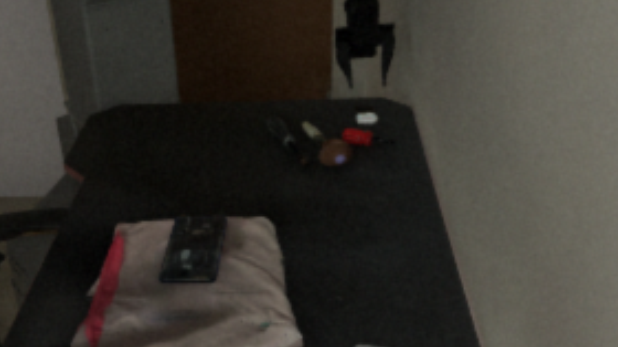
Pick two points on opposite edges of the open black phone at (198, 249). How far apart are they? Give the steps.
True size ≈ 7.7 cm
Endpoints: (166, 249), (222, 249)
Size in pixels = 222 − 166 = 56 px
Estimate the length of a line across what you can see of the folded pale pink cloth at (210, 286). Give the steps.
True size ≈ 24.2 cm
Endpoints: (93, 301), (284, 277)
Size in pixels = √((284 − 93)² + (301 − 277)²) = 193 px
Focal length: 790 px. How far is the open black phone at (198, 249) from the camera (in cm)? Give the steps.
Depth = focal length × true size ÷ size in pixels = 790 × 7.7 ÷ 56 = 108.6 cm
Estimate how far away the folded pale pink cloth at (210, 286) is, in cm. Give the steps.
Depth = focal length × true size ÷ size in pixels = 790 × 24.2 ÷ 193 = 99.1 cm
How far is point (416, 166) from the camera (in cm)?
125.2
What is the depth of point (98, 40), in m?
1.468
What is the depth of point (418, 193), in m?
1.180
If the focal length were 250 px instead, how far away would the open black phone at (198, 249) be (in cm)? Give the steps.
Depth = focal length × true size ÷ size in pixels = 250 × 7.7 ÷ 56 = 34.4 cm
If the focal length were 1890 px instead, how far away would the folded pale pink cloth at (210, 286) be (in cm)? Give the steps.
Depth = focal length × true size ÷ size in pixels = 1890 × 24.2 ÷ 193 = 237.0 cm
